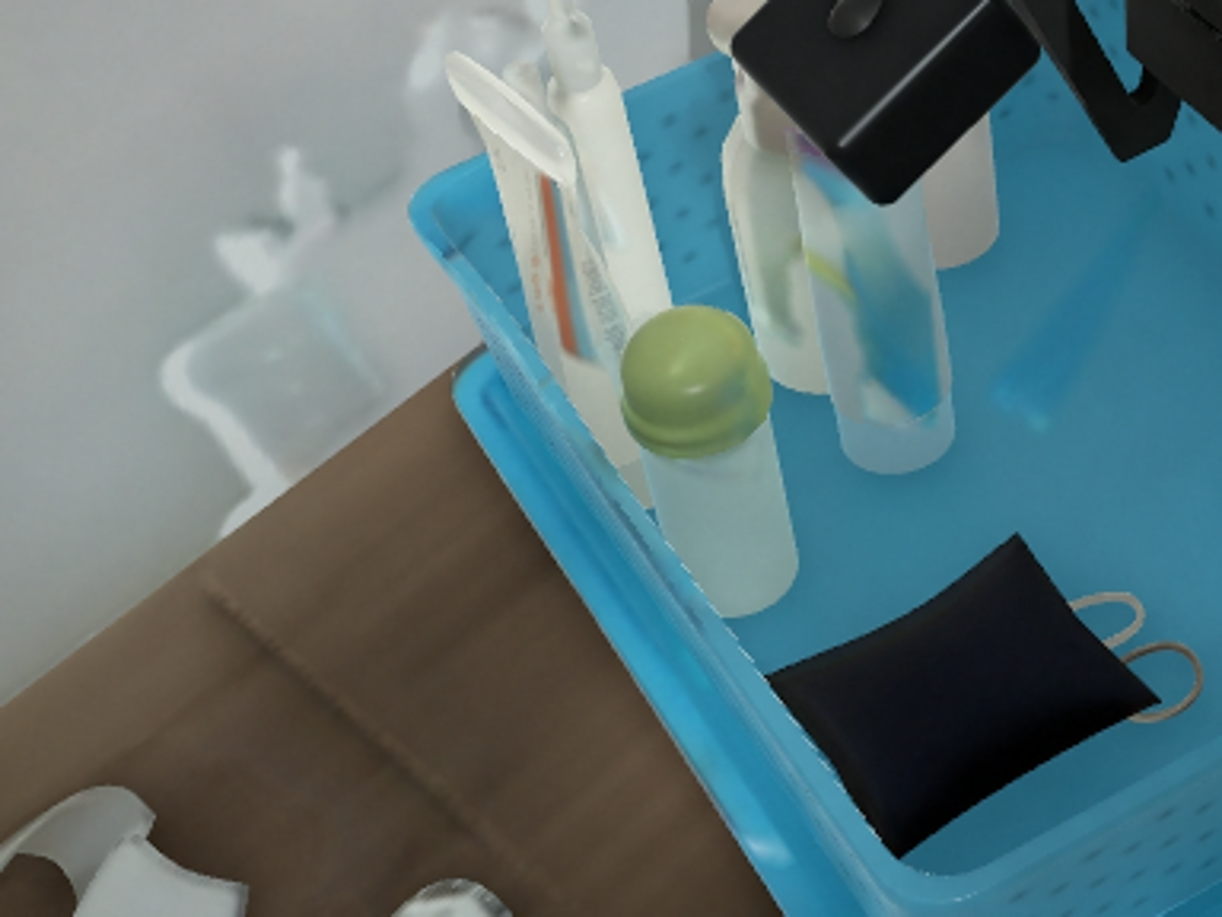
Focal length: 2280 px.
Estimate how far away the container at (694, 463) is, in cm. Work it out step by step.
True size ≈ 3.4 cm
Endpoints: (646, 473), (776, 448)
Size in pixels = √((776 − 646)² + (473 − 448)²) = 132 px
Depth = focal length × true size / size in pixels = 2280 × 3.4 / 132 = 58.7 cm
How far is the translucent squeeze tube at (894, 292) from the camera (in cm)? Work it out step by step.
True size ≈ 3.4 cm
Endpoints: (814, 305), (938, 285)
Size in pixels = √((938 − 814)² + (305 − 285)²) = 126 px
Depth = focal length × true size / size in pixels = 2280 × 3.4 / 126 = 61.5 cm
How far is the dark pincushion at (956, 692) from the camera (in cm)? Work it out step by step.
True size ≈ 7.3 cm
Endpoints: (834, 766), (1078, 619)
Size in pixels = √((1078 − 834)² + (766 − 619)²) = 285 px
Depth = focal length × true size / size in pixels = 2280 × 7.3 / 285 = 58.4 cm
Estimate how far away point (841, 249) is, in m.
0.60
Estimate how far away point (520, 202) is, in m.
0.59
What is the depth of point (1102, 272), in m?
0.70
